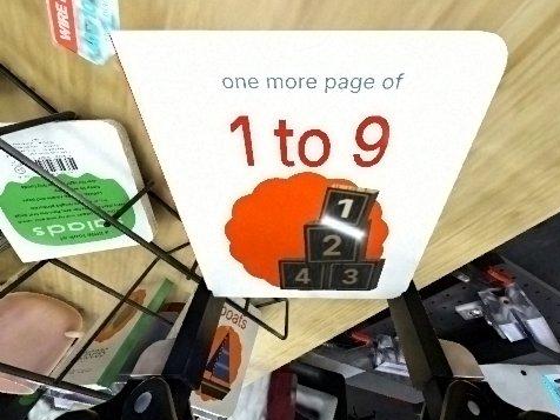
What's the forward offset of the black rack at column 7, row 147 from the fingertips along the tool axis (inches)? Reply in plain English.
1.1 in along the approach axis.
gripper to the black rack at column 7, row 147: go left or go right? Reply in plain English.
The answer is left.
